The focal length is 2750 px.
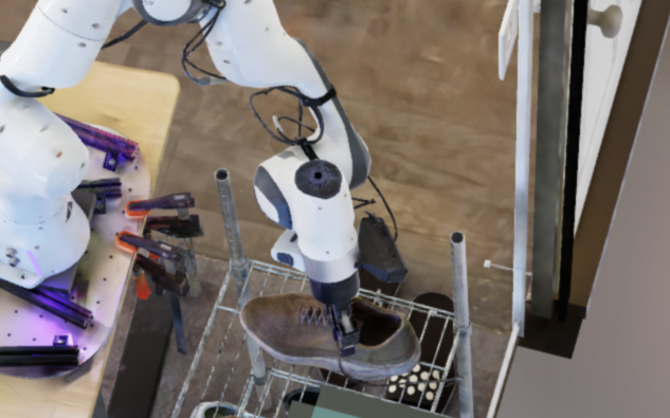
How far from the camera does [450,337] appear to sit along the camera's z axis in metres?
4.986

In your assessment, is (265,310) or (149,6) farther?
(265,310)

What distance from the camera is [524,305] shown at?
4889 mm

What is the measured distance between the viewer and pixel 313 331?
169.86 inches

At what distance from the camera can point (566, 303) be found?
4.968 metres

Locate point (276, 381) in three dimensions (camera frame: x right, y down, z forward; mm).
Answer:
(-106, 313, 4988)

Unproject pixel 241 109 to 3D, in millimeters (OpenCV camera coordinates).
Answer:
(-178, -190, 5258)

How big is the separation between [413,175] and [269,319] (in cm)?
90.5

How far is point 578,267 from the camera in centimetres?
501.7

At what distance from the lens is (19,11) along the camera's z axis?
5.383 metres

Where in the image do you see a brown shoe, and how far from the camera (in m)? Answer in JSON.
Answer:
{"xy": [398, 346], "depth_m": 4.288}

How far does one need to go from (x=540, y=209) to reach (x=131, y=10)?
43.67 inches

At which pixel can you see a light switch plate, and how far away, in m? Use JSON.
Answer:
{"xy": [507, 44], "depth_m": 3.874}

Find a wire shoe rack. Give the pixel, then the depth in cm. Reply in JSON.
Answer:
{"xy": [231, 233], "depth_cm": 433.9}

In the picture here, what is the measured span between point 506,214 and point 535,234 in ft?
1.286

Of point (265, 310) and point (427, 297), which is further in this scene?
point (427, 297)

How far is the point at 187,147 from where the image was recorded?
17.146ft

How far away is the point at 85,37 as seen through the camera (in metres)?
3.878

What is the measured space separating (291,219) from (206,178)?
1.186 metres
